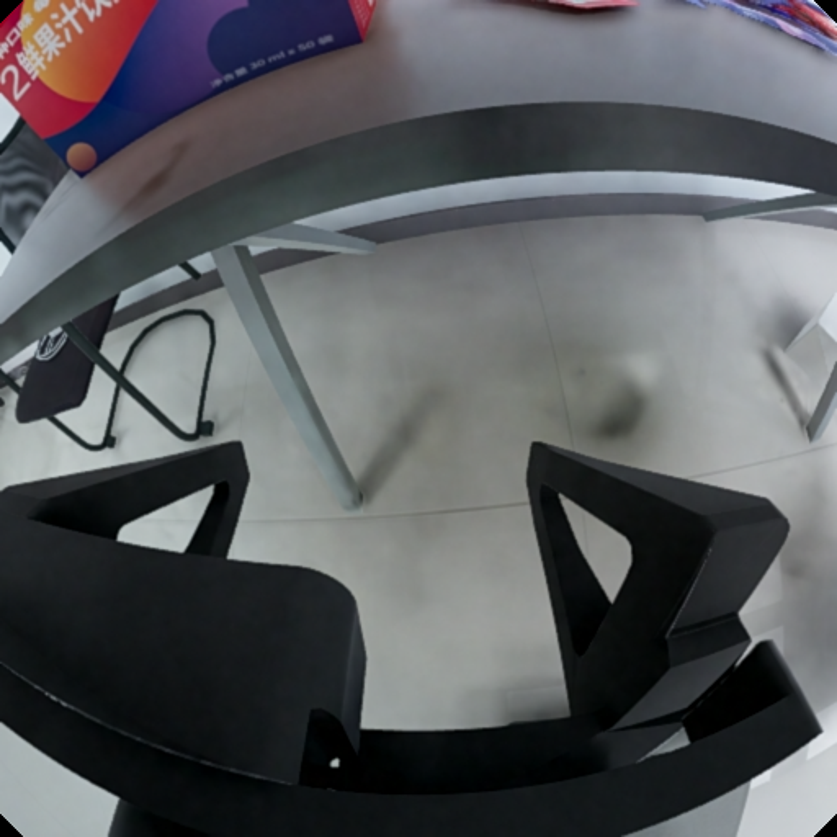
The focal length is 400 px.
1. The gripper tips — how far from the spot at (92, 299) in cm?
Around 15.0 cm, I'd say.
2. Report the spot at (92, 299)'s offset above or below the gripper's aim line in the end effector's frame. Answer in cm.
The gripper should go 5.4 cm up.
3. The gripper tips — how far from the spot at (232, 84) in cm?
Around 20.6 cm, I'd say.
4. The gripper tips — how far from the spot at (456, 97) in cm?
Around 11.0 cm, I'd say.
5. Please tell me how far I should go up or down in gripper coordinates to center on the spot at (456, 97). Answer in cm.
Go 10.7 cm up.
